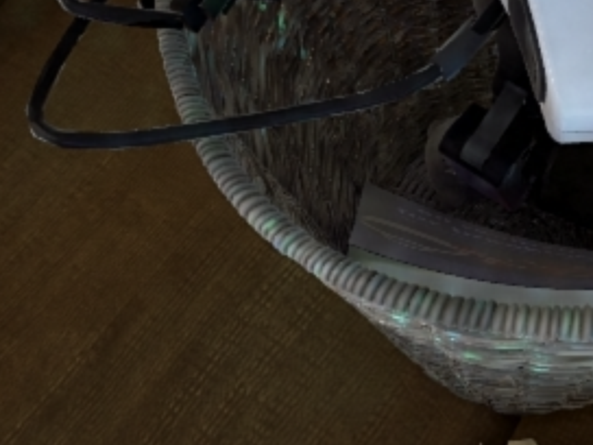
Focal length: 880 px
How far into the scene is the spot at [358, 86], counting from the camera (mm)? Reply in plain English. 482 mm, roughly.
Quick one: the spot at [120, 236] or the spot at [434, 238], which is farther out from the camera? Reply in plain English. Looks like the spot at [120, 236].
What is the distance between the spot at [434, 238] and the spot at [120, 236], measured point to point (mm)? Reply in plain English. I'd say 236 mm.
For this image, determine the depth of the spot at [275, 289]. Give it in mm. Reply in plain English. 533 mm.
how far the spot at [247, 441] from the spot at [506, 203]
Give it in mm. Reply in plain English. Approximately 232 mm.
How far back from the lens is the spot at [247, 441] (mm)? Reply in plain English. 498 mm from the camera.
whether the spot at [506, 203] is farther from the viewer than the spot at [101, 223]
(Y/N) N
